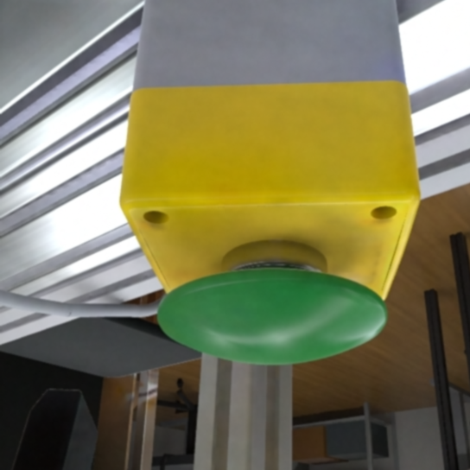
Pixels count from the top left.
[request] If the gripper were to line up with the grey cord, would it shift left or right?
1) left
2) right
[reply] 1
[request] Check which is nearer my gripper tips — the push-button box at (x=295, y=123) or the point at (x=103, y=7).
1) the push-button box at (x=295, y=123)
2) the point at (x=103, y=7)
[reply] 1
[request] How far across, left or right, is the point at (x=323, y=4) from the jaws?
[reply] right: 0.010 meters
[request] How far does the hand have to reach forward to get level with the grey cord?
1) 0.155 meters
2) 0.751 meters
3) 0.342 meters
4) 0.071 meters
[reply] 1
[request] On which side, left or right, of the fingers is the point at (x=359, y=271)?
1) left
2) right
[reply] 2
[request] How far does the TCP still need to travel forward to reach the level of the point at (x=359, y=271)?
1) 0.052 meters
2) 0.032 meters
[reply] 1
